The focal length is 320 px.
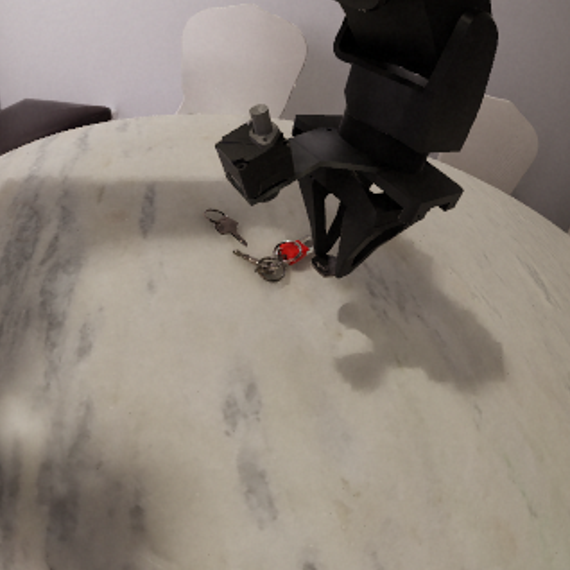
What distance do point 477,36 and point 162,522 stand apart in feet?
0.991

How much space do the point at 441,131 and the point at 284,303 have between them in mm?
196

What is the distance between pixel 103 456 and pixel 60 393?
0.055m

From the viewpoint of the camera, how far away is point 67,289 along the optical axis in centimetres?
23.1

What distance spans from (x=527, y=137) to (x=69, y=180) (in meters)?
1.265

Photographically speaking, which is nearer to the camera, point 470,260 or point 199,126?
point 470,260

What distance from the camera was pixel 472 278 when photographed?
398mm

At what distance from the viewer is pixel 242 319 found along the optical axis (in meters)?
0.264

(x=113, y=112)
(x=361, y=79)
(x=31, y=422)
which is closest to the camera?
(x=361, y=79)

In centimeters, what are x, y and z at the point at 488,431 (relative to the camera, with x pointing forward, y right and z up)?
(24.5, 19.6, -14.1)

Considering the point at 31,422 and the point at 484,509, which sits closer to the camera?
the point at 31,422

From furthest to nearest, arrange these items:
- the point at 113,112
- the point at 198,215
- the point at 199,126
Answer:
1. the point at 113,112
2. the point at 199,126
3. the point at 198,215

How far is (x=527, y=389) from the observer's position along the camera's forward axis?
0.950 feet

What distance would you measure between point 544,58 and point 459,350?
130.6 cm

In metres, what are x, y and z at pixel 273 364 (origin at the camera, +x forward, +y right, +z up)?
(0.244, -0.008, -0.062)

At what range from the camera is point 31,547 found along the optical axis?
10.3cm

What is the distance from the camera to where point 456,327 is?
0.326m

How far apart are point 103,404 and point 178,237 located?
0.180m

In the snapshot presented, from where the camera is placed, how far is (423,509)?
188mm

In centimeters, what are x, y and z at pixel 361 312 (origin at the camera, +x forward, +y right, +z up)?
(30.4, 7.3, -2.7)

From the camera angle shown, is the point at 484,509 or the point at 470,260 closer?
the point at 484,509

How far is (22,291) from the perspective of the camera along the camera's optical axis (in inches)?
8.41

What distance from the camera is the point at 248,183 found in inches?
4.89
